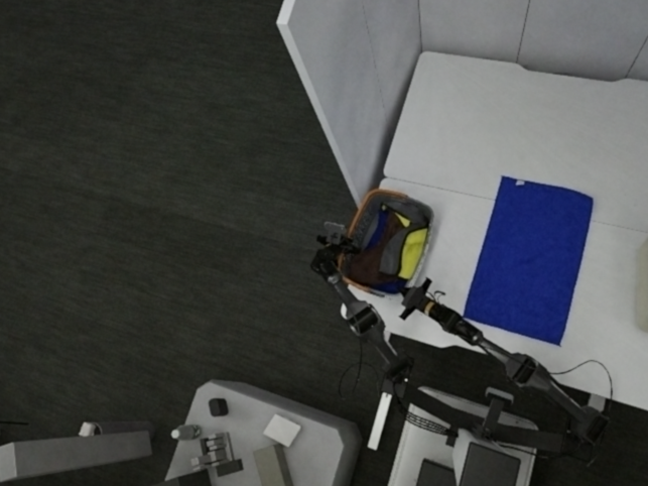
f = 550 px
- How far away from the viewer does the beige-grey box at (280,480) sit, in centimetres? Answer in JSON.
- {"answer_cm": 209}
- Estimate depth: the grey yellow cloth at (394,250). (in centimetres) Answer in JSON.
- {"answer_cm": 201}
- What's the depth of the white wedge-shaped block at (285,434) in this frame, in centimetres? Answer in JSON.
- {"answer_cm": 222}
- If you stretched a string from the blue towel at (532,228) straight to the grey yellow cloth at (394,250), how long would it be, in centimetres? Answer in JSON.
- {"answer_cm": 53}
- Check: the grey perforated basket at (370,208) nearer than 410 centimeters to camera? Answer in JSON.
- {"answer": true}
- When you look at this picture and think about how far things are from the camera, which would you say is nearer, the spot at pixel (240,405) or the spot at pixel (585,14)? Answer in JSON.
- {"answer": "spot at pixel (585,14)"}
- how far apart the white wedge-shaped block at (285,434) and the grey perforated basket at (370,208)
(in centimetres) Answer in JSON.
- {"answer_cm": 98}
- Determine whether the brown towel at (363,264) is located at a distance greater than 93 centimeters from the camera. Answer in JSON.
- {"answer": true}
